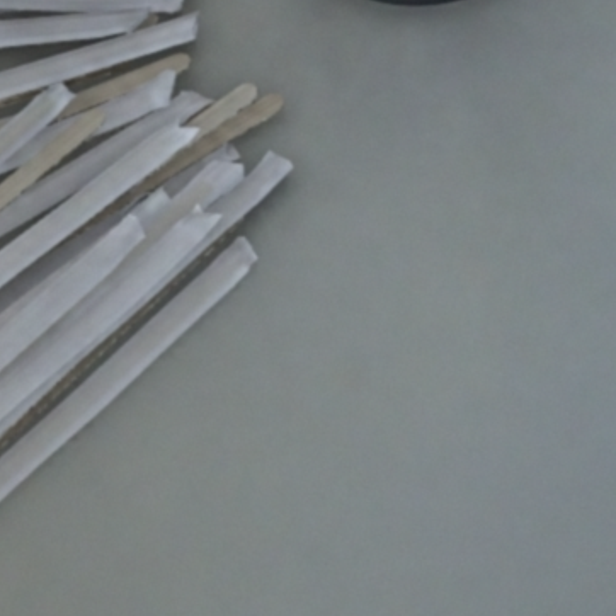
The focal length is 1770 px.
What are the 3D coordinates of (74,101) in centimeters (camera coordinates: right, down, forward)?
(-7.1, -6.3, 53.7)

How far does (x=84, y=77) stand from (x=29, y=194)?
1.79 inches

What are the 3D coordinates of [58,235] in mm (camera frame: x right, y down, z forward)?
(-72, -21, 509)

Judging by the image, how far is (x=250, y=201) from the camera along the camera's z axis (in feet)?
1.660

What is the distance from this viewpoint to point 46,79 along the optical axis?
1.770 feet

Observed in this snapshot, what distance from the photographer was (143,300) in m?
0.496

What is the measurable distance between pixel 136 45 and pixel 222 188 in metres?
0.062

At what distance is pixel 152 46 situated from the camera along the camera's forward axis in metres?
0.539

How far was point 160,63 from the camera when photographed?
538 mm

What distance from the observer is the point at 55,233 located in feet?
1.671

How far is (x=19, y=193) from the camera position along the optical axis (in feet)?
1.711

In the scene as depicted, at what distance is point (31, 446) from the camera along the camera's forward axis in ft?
1.589

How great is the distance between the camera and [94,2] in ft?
1.816

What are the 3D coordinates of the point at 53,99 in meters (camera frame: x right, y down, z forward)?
(-0.077, -0.063, 0.534)
